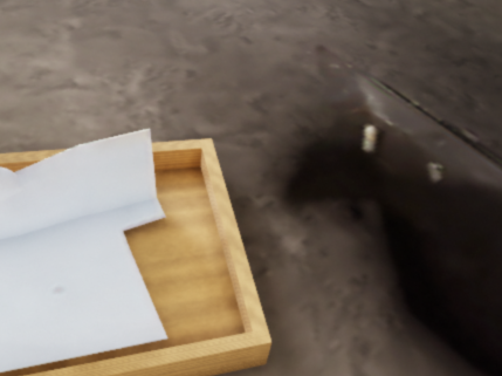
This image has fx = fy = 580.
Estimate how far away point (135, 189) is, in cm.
33.2
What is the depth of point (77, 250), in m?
0.32
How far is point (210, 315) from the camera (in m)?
0.31
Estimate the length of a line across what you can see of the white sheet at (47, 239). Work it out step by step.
Actual size ≈ 9.5 cm
Endpoints: (32, 165), (71, 358)
Size in pixels = √((71 − 32)² + (358 − 165)²) = 197 px
